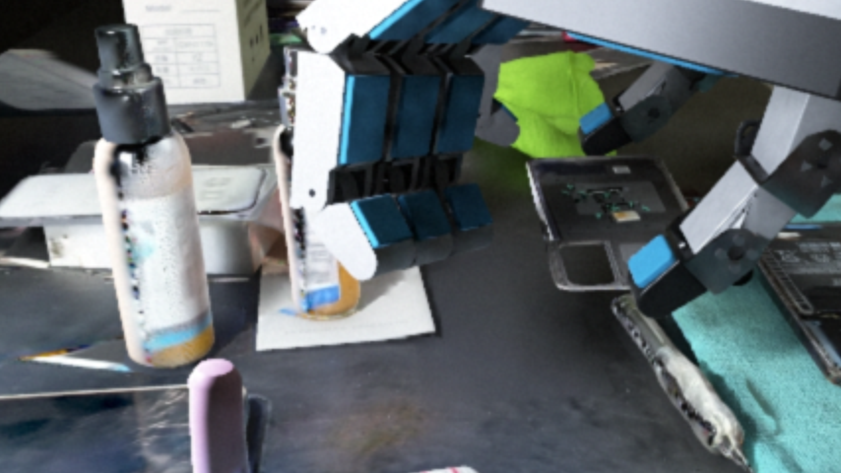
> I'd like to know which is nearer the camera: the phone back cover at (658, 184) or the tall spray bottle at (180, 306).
The tall spray bottle
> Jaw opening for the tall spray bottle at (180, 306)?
1.5 inches
